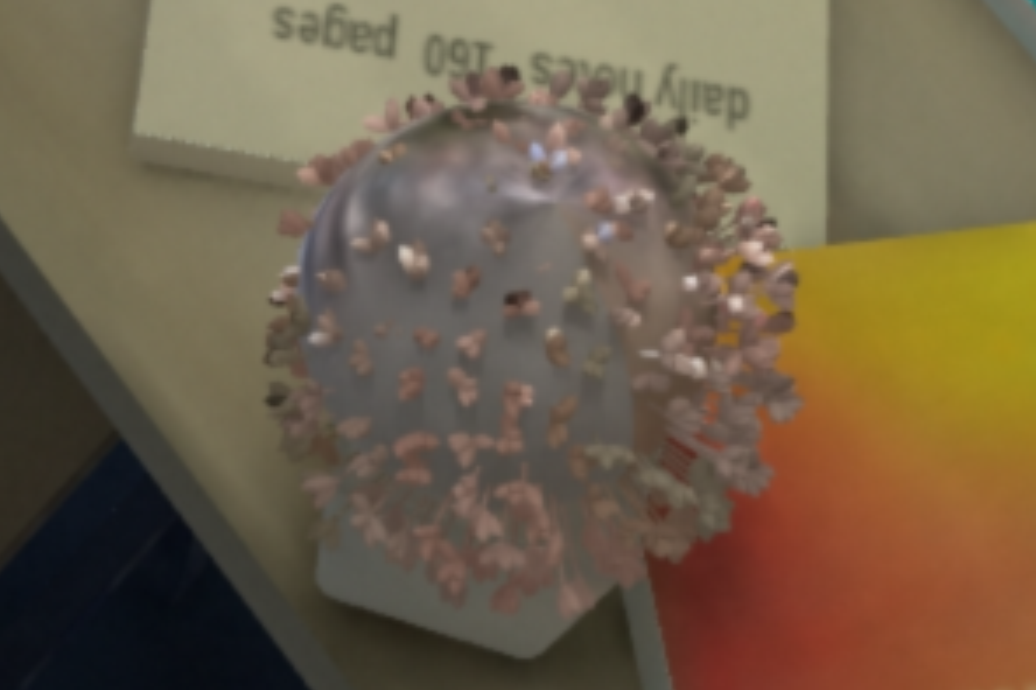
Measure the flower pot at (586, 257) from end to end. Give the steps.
Real size ≈ 12.3 cm
Edge pixels: (283, 429), (797, 276)
Size in the image = √((797 − 283)² + (429 − 276)²) = 536 px
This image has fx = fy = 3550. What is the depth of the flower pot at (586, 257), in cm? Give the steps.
Distance from the camera = focal length × real size / size in the image = 3550 × 12.3 / 536 = 81.5 cm
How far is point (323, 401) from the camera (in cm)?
80.3
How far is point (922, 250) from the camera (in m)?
0.967
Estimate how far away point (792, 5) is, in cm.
100.4
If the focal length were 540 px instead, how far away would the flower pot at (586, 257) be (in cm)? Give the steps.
Distance from the camera = focal length × real size / size in the image = 540 × 12.3 / 536 = 12.4 cm
